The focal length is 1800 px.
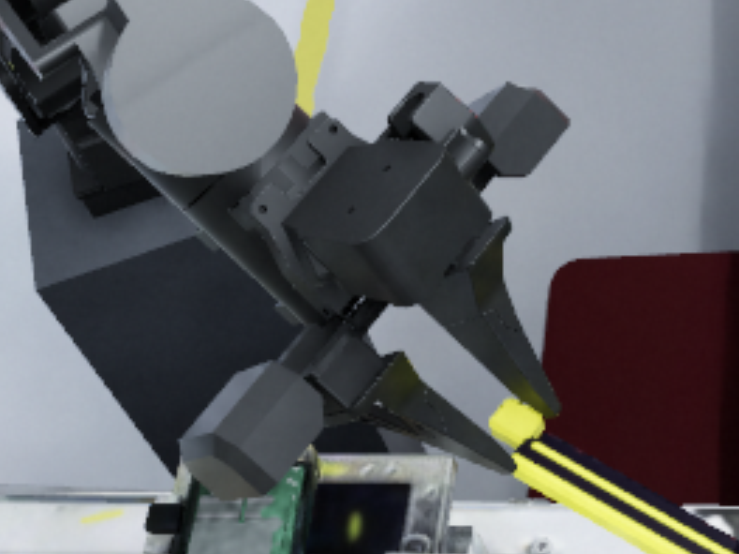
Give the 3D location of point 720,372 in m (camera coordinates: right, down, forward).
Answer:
(0.255, 0.069, 1.296)

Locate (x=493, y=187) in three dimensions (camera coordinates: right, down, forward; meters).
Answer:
(0.142, -0.103, 2.056)

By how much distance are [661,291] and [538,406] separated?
2.250ft

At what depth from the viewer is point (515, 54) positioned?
7.107 ft

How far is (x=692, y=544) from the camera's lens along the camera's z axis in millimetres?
642

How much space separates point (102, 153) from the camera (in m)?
1.02

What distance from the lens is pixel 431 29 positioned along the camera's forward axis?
222.9 cm

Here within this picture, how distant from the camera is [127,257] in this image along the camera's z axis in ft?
3.42

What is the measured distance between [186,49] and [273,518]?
253mm

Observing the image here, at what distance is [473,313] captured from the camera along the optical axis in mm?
670

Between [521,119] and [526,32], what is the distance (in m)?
1.54

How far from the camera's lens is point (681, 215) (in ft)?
6.43

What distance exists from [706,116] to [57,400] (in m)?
0.80

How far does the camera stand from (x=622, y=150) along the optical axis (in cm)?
203.6

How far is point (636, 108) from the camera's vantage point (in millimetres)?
2066

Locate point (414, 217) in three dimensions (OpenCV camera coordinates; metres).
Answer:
(0.015, -0.019, 0.586)
